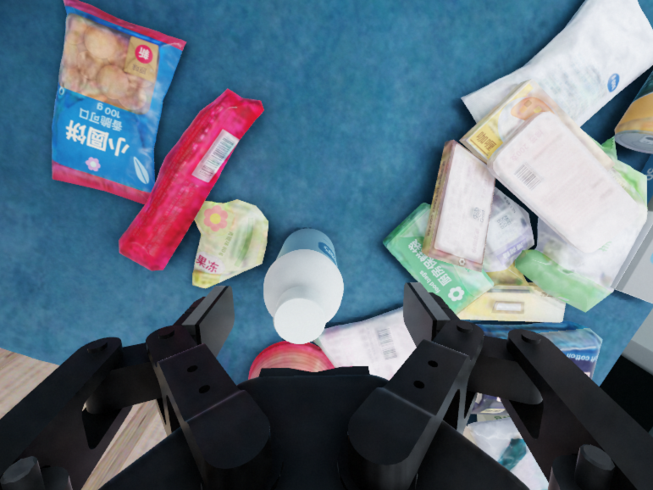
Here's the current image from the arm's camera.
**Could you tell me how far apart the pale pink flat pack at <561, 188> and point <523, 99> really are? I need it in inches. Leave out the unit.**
3.7

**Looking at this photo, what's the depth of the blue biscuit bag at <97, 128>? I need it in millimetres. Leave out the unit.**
290

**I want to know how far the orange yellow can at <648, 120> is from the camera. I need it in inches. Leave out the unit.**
10.8

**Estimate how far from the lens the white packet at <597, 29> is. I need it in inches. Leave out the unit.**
10.3

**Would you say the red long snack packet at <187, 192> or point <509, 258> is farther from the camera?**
point <509, 258>

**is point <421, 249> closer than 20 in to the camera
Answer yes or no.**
yes

